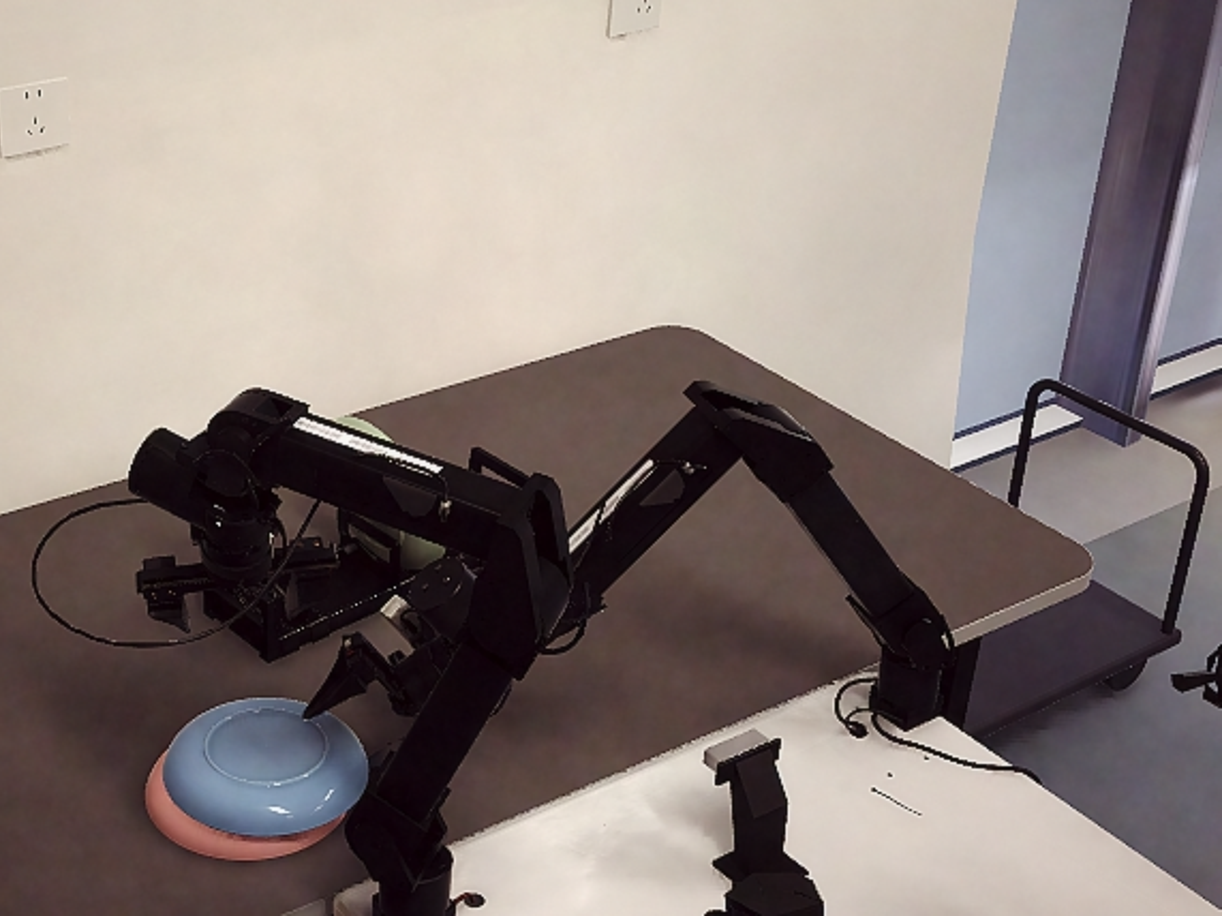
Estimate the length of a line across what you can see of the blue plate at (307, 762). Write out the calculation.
Real size ≈ 19.3 cm
Edge pixels: (163, 767), (368, 767)
Size in the image = 368 − 163 = 205 px
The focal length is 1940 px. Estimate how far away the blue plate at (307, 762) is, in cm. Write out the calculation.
Depth = focal length × real size / size in the image = 1940 × 19.3 / 205 = 182.6 cm
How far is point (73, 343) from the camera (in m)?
2.259
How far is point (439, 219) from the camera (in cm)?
249.4
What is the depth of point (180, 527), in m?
2.280
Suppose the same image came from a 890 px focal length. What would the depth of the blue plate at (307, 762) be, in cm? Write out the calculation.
Depth = focal length × real size / size in the image = 890 × 19.3 / 205 = 83.8 cm
